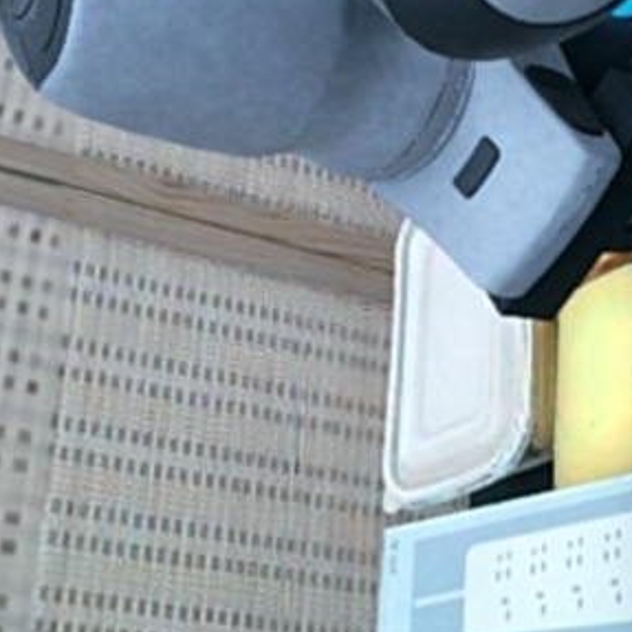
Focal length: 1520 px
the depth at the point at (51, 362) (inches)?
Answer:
Estimated at 46.7 inches.
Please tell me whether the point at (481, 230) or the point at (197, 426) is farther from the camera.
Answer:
The point at (197, 426) is further away.
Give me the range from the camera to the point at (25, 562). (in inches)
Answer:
Maybe 44.6 inches.
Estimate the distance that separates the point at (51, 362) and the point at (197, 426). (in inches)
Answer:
5.0 inches
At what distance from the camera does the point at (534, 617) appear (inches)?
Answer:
About 26.8 inches from the camera.
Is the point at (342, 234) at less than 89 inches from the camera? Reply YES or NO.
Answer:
YES
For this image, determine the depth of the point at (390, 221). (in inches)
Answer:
53.2 inches, roughly.
